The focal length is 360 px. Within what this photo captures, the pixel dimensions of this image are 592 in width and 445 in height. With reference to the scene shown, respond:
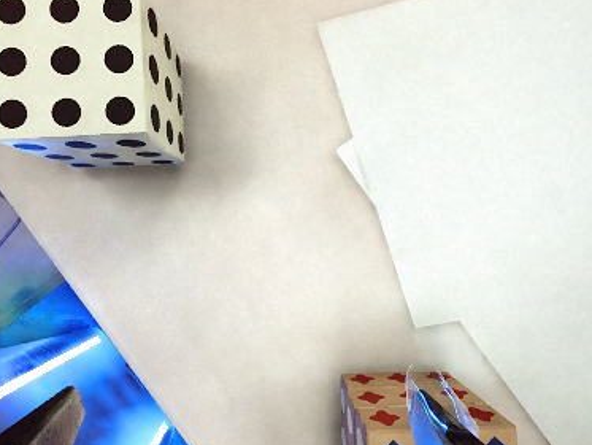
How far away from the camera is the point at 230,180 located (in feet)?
0.633

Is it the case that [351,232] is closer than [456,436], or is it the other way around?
[456,436]

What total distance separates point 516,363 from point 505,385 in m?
0.014

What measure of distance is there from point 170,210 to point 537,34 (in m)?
0.220

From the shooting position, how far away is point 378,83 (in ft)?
0.643

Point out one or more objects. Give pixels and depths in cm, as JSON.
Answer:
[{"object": "white puzzle cube", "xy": [51, 73], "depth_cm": 13.4}]

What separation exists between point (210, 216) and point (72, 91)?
8.3 cm

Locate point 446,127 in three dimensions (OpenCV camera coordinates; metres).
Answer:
(0.081, -0.051, 0.197)

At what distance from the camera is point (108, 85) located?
13.5 centimetres

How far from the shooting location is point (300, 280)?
0.632 feet

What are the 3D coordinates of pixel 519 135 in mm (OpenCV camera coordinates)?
(121, -47, 199)

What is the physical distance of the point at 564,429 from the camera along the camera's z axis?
0.193m

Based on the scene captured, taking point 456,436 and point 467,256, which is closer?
point 456,436

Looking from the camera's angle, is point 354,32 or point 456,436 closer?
point 456,436

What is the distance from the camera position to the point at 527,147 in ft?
0.651

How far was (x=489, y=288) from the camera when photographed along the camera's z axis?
195 millimetres

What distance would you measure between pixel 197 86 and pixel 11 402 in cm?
51.1

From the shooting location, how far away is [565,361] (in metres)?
0.195
